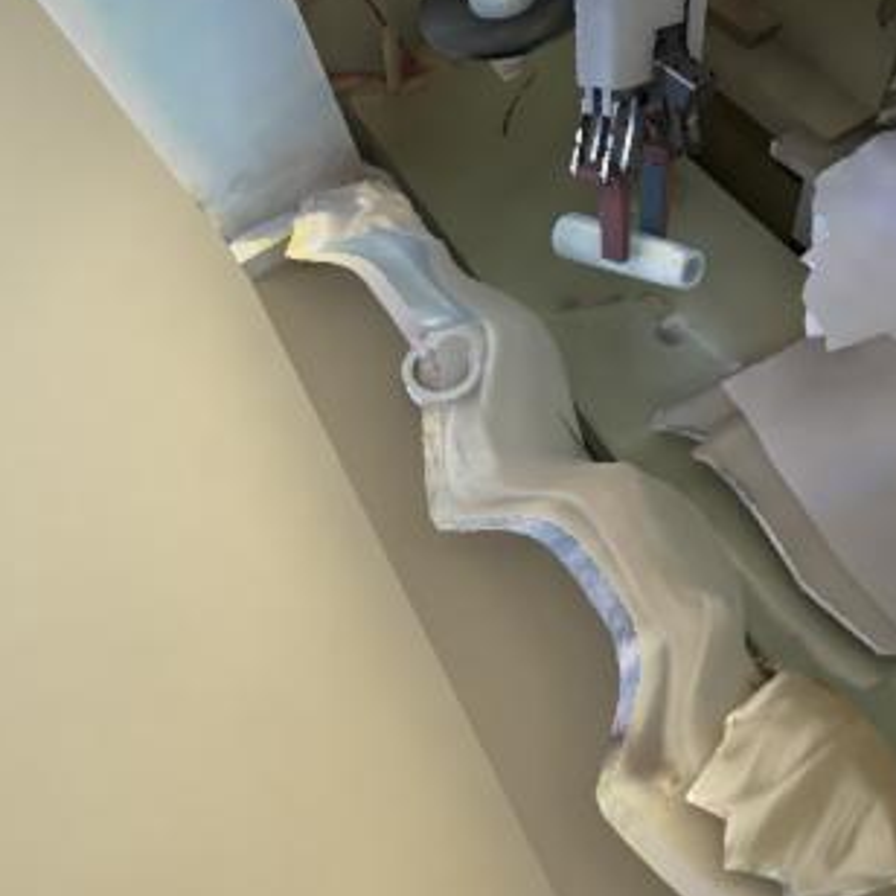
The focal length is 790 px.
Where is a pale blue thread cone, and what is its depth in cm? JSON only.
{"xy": [647, 248], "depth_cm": 56.1}
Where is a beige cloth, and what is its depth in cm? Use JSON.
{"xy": [818, 760], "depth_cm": 37.0}
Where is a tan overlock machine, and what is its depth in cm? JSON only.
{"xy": [801, 24], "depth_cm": 62.7}
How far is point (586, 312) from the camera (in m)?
0.704
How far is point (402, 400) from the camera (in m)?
0.571
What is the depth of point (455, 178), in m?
0.817
